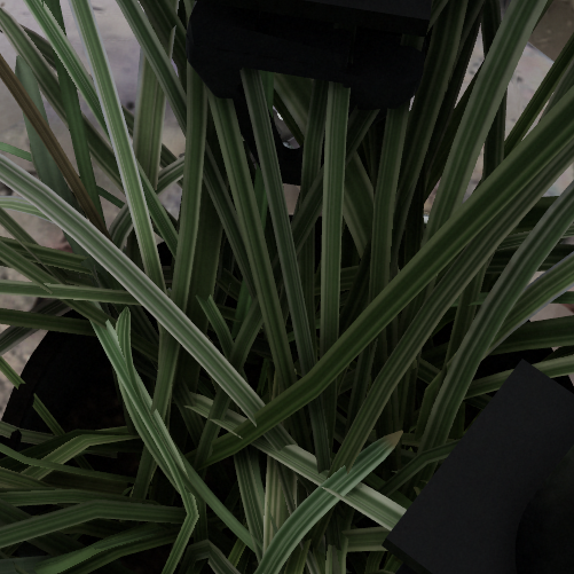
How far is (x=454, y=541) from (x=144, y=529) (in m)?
0.14

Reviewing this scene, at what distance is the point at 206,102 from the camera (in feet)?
1.26

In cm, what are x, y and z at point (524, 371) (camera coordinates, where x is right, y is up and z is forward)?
(6.3, -2.3, 33.1)

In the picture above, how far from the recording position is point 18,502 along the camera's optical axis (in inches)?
15.21

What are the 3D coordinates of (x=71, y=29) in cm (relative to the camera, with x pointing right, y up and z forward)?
(-12.5, 15.0, 70.7)

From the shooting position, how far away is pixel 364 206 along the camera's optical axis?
1.345 feet

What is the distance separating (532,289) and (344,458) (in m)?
0.08

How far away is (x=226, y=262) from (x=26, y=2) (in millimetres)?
112

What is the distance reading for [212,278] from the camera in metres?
0.41

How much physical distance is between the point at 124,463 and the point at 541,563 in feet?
0.63

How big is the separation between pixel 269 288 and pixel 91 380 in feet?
0.36

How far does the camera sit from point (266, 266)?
37.5 centimetres

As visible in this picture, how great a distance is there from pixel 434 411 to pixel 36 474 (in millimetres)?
131

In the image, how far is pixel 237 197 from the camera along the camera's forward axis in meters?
0.37

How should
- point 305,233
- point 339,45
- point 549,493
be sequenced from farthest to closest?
1. point 305,233
2. point 339,45
3. point 549,493

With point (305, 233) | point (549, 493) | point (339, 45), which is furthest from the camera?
point (305, 233)

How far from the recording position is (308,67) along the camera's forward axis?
13.51 inches

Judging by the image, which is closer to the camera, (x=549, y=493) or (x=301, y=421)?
(x=549, y=493)

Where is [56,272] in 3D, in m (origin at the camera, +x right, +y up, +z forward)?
(-0.079, 0.005, 0.416)

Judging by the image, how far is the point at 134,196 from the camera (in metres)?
0.40

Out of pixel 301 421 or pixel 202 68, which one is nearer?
pixel 202 68

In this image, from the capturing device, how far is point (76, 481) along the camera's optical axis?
1.375 ft
